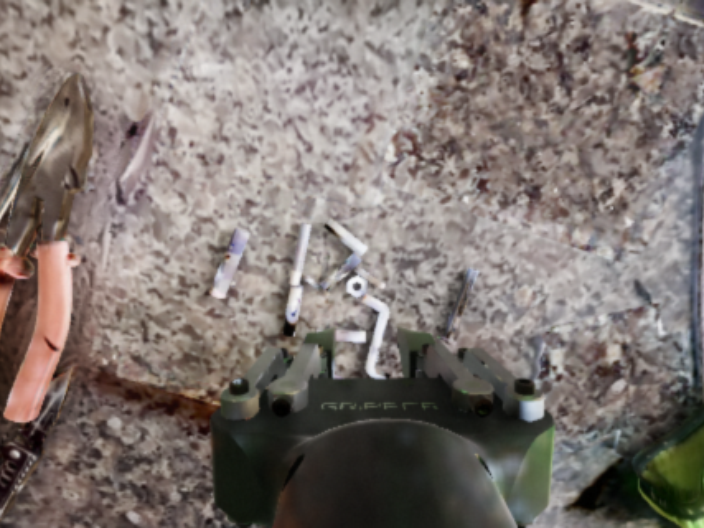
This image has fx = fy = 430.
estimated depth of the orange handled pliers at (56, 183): 251 mm.
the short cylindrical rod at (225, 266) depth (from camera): 264 mm.
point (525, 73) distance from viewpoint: 259 mm.
